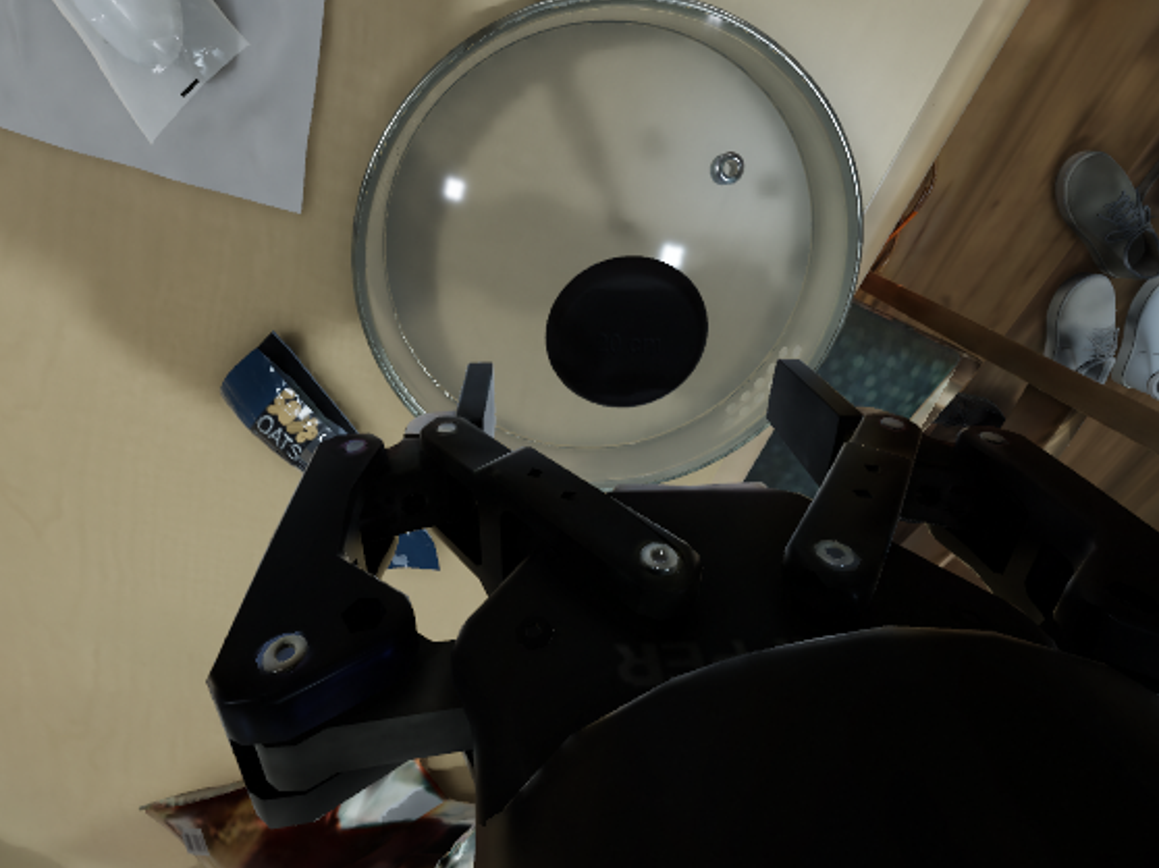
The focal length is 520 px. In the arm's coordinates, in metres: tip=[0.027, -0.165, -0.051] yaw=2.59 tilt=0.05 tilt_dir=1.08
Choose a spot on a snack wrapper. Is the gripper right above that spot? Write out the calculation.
Snack wrapper: at (298, 424)
Going straight down, the gripper lands at: (613, 338)
Gap right in the image ≈ -0.146 m
Gap up in the image ≈ -0.060 m
Image right, in the arm's axes = (cos(yaw), sin(yaw)) = (cos(2.59), sin(2.59)) = (-0.852, 0.524)
Image up, in the arm's axes = (-sin(yaw), cos(yaw)) = (-0.524, -0.852)
Move = gap right · image right + gap up · image up = -0.146 · (-0.852, 0.524) + (-0.060) · (-0.524, -0.852) = (0.156, -0.025) m
Goal = tip + move = (0.027, -0.165) + (0.156, -0.025) = (0.183, -0.190) m
Distance to move = √(0.156² + (-0.025)²) = 0.158 m
Lined up (within 0.02 m)? 0.158 ≥ 0.02, so no
